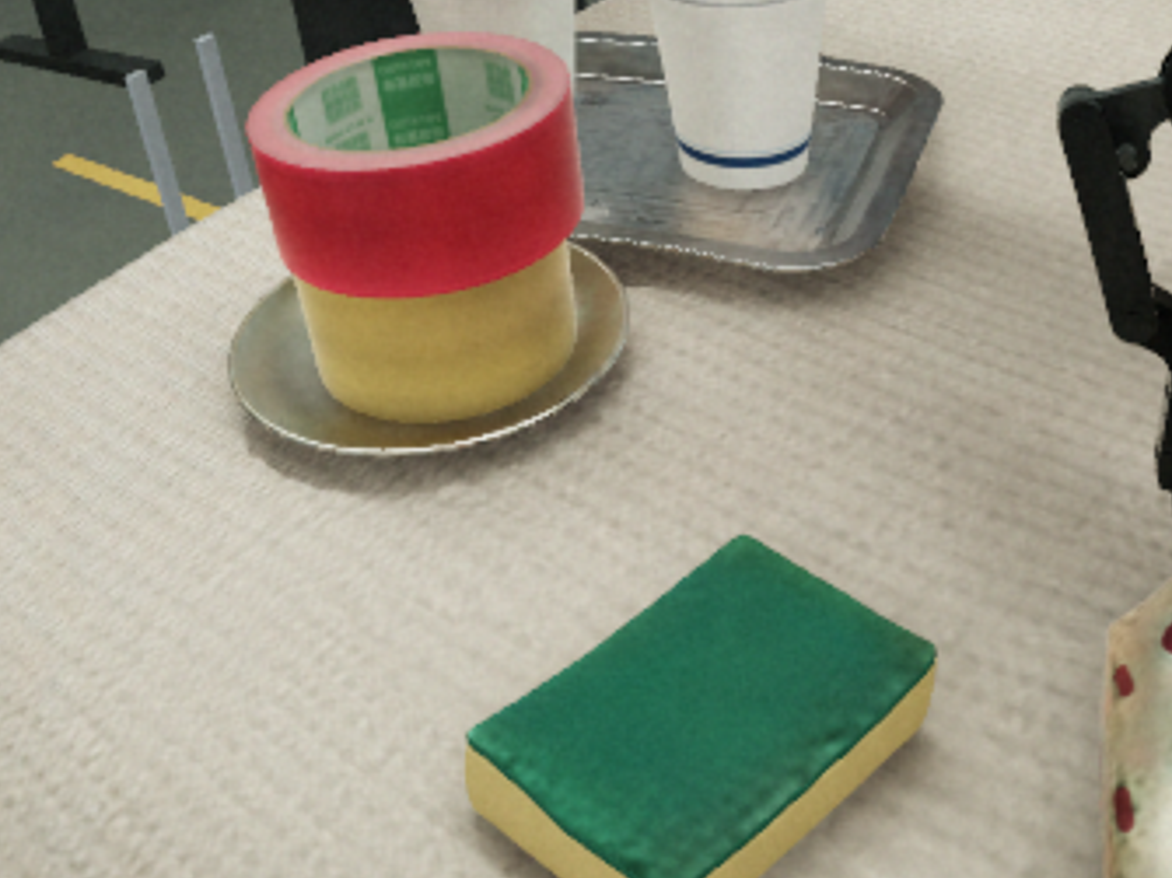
(1) How far is the white cup at (729, 127) located from the yellow tape at (453, 337), in millimeters? Tell me briefly.
Solution: My estimate is 167 mm.
(2) What width must the gripper clear to close on the red tape at (491, 152), in millimeters? Tell me briefly.
Solution: Roughly 96 mm.
(3) How far is the plate at (295, 411) from me, looking through this camera, in millimeters? Tell me briefly.
Solution: Depth: 454 mm.
